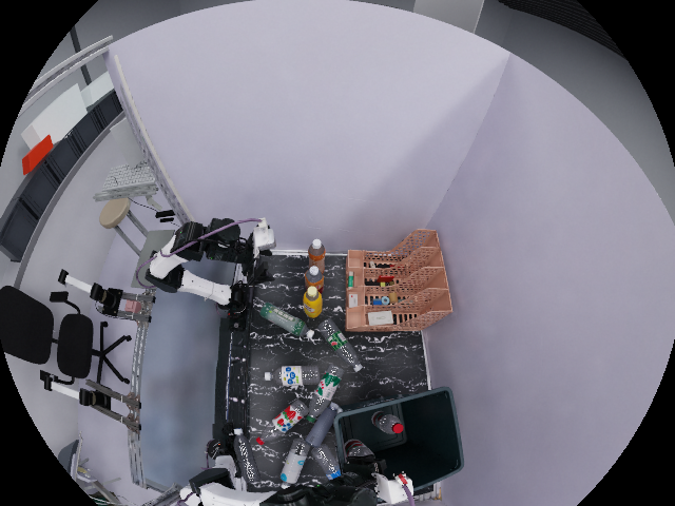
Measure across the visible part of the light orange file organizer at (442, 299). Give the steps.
Actual size ≈ 34.9 cm
Opposite edges: (397, 245), (398, 330)
Apparent size = √((398 − 397)² + (330 − 245)²) = 85 px
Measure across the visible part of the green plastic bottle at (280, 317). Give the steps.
Actual size ≈ 20.5 cm
Opposite edges: (261, 307), (308, 333)
Apparent size = √((308 − 261)² + (333 − 307)²) = 54 px
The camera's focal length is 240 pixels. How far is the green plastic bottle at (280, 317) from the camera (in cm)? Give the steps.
Distance from the camera = focal length × actual size ÷ apparent size = 240 × 20.5 ÷ 54 = 91.1 cm
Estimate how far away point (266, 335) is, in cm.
87.6
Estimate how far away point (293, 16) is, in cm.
33.4
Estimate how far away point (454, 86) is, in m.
0.466
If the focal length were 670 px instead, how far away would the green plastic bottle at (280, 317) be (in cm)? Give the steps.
Distance from the camera = focal length × actual size ÷ apparent size = 670 × 20.5 ÷ 54 = 254.4 cm
